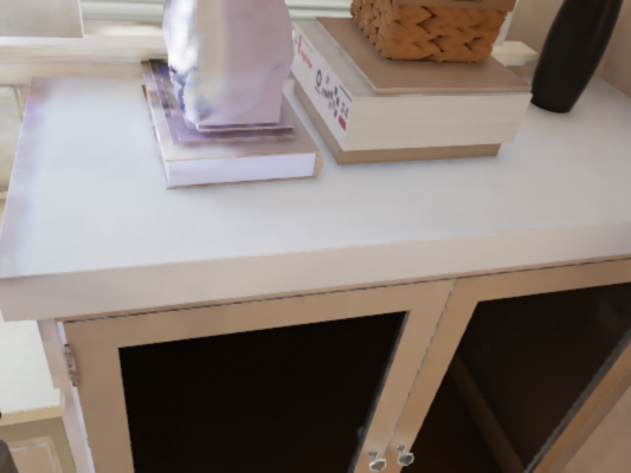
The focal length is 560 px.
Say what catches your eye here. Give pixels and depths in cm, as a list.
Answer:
- cupboard door (580, 324): 96.9 cm
- reading material (163, 66): 82.3 cm
- brown book (478, 79): 74.5 cm

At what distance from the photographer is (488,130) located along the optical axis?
77.3cm

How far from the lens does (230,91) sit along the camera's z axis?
2.171 feet

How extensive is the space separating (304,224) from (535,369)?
0.61 metres

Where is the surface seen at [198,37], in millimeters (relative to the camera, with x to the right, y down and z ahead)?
(-130, -221, 622)

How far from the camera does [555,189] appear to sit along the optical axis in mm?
801

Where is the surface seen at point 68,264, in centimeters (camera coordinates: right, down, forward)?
(-24.6, 2.8, 55.7)

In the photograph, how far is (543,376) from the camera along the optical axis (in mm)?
1057

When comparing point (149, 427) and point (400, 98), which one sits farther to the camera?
point (149, 427)

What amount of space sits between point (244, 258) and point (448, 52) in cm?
40.7

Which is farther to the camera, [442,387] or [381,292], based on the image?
[442,387]

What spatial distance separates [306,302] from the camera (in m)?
0.71

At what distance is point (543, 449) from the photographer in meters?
1.30

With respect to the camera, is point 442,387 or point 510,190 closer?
point 510,190

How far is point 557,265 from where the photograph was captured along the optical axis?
0.82 m

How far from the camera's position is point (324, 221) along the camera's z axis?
0.67 meters

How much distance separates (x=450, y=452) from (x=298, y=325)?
1.969ft

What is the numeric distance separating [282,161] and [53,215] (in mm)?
271
